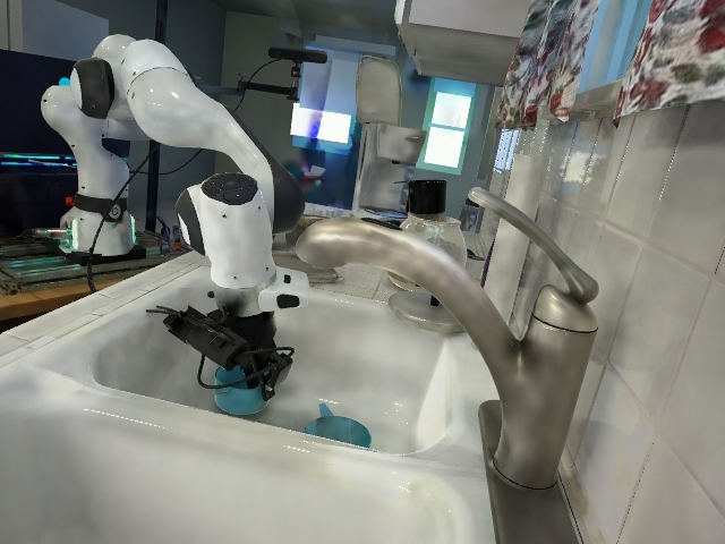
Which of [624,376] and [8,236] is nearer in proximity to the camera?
[624,376]

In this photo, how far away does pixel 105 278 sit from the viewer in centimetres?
123.2

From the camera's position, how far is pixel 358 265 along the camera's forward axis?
108.3cm

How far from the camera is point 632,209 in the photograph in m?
0.461

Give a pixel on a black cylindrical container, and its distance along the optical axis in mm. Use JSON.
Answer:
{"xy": [429, 196], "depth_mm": 932}

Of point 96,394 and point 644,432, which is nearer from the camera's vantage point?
point 644,432

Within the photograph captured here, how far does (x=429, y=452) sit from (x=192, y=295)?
1.596 ft

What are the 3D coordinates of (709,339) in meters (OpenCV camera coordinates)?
(0.212, 0.041, 0.306)

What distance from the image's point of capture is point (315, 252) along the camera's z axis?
1.508 ft

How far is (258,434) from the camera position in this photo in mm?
486

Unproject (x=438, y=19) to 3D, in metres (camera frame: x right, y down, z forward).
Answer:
(0.138, -0.456, 0.906)

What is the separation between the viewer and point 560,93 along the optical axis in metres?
0.539

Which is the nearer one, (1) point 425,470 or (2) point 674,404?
(2) point 674,404

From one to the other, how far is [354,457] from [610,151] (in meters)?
0.425

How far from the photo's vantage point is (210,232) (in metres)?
0.618

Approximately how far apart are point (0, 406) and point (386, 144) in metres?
1.130

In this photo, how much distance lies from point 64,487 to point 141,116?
0.536 m

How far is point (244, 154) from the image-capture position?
2.548 ft
